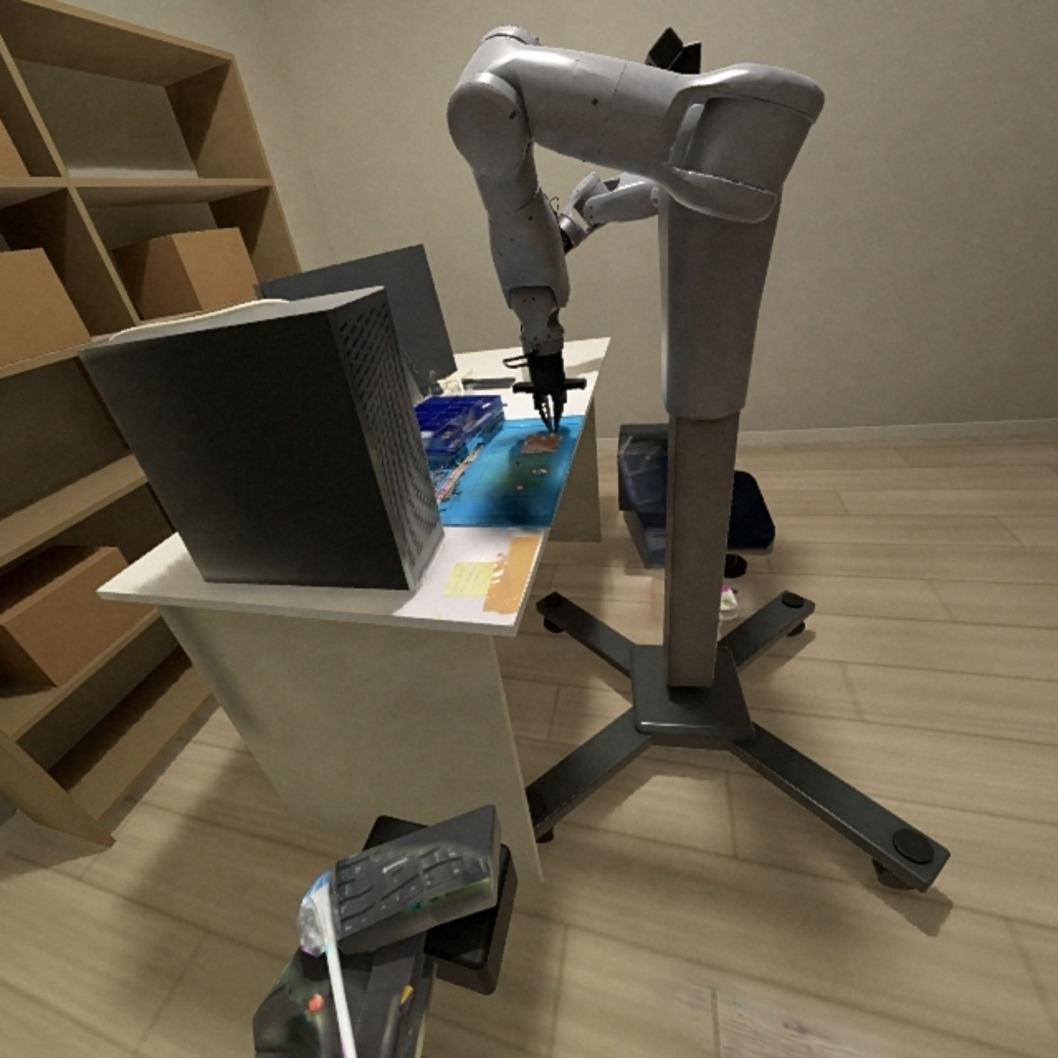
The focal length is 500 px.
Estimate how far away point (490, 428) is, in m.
1.091
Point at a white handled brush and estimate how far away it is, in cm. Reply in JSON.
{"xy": [319, 921], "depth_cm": 57.8}
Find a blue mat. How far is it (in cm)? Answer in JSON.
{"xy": [490, 475], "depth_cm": 94.1}
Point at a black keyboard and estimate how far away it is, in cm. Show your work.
Location: (450, 868)
Endpoints: (335, 913), (498, 852)
Apparent size = √((498 - 335)² + (913 - 852)²) = 174 px
True size ≈ 20.2 cm
Depth = focal length × true size / apparent size = 500 × 20.2 / 174 = 58.0 cm
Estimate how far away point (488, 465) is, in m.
0.980
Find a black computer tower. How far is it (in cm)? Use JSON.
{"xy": [230, 457], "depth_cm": 63.2}
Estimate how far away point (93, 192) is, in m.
1.322
